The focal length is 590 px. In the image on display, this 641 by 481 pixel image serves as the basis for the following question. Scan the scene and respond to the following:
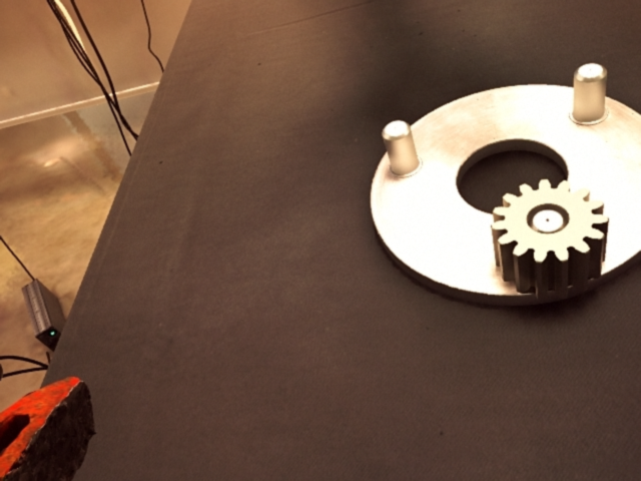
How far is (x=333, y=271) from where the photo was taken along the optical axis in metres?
0.29

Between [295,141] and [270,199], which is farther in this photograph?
[295,141]

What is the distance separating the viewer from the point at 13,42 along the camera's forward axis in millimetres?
1417

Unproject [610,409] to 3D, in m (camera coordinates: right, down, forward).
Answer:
(0.103, 0.060, 0.209)

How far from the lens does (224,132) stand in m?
0.39

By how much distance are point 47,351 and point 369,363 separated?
1553mm

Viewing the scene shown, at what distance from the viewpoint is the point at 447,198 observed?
0.28m

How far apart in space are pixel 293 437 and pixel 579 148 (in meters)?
0.19

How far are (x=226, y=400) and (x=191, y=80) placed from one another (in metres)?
0.28

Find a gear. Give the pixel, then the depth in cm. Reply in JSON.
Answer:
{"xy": [570, 268], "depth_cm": 22.5}

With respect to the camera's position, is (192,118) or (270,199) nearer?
(270,199)

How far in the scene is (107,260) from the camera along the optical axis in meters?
0.34

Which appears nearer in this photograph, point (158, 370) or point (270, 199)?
point (158, 370)

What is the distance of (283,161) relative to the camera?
0.35m

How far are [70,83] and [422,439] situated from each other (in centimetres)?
152.1

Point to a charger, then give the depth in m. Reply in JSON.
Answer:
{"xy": [39, 308], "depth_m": 1.558}

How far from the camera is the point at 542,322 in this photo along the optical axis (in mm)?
237

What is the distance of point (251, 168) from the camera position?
35.7 cm

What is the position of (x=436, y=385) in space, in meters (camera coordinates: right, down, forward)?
(0.046, 0.058, 0.234)
